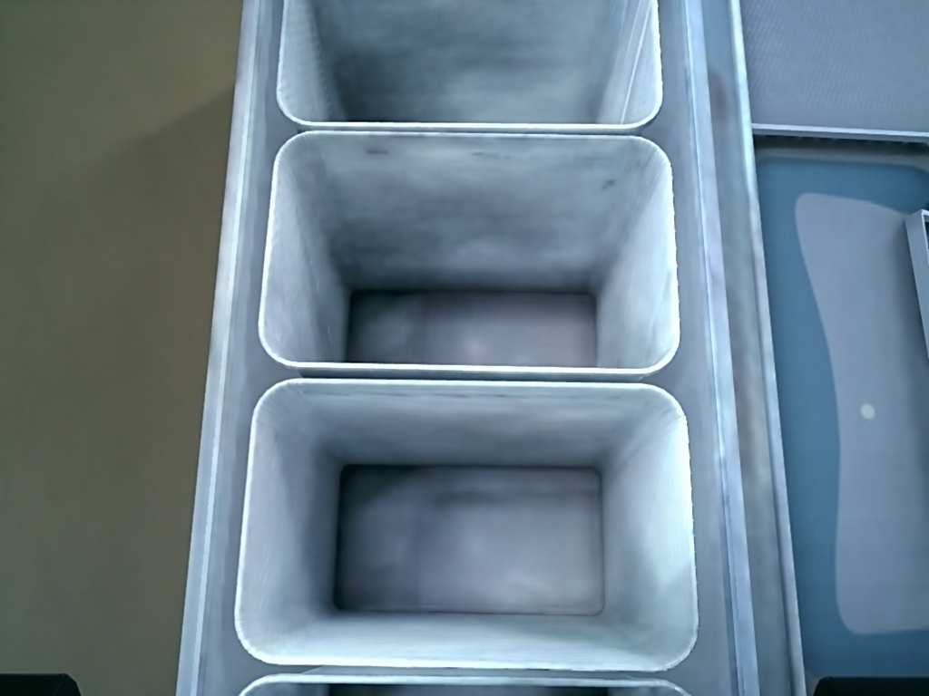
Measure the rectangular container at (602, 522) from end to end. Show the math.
True size ≈ 9.3 cm
Edge pixels: (242, 519), (693, 528)
Size in the image = sqrt((693 - 242)^2 + (528 - 519)^2) = 451 px
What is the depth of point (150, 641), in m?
0.247
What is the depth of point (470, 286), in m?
0.266
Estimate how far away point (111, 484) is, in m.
0.260
